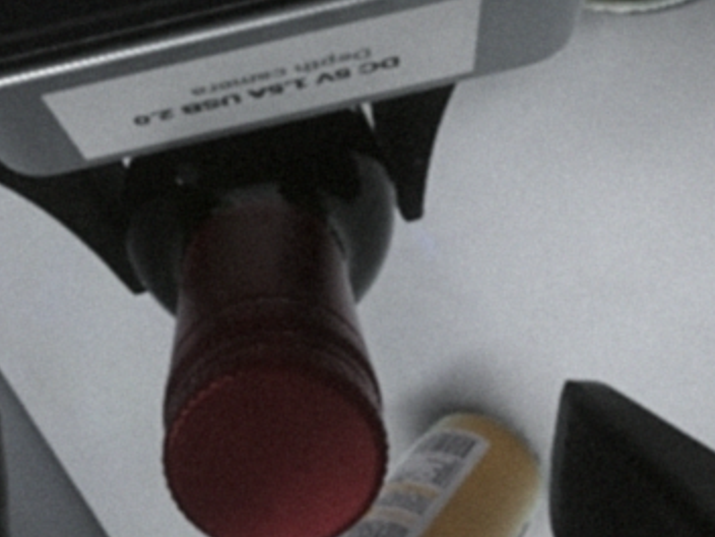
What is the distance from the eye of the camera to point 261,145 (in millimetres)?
177

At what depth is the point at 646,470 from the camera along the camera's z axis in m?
0.098

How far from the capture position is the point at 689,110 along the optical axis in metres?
0.328

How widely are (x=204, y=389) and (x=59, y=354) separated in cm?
43.1

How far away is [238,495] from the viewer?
12.0 cm

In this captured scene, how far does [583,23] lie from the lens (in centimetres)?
33.4

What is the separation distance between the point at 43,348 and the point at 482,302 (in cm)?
26.9

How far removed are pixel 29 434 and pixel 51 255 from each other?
11.9 centimetres

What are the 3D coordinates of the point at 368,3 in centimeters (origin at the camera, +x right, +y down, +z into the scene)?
(0.1, -2.6, 9.1)

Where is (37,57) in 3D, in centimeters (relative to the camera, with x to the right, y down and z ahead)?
(-3.2, -2.1, 8.9)

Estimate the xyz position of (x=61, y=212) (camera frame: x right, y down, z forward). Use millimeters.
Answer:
(-64, -12, 194)

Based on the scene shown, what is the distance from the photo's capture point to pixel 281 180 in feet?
0.569

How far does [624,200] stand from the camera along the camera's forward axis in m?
0.348

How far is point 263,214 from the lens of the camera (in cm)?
15.9

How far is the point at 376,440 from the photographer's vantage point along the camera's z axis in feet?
0.391
